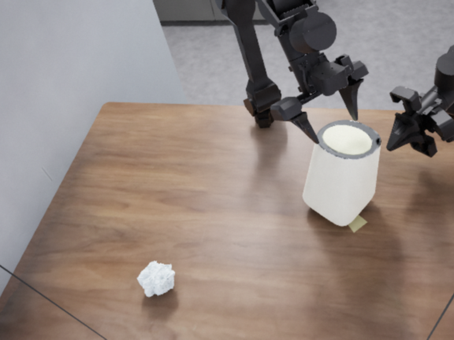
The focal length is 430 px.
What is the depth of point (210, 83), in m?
2.43
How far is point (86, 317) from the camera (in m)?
0.90
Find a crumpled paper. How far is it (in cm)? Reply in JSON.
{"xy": [158, 283], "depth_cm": 86.2}
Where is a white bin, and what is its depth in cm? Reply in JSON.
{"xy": [348, 185], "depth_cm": 85.5}
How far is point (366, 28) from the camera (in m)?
2.59
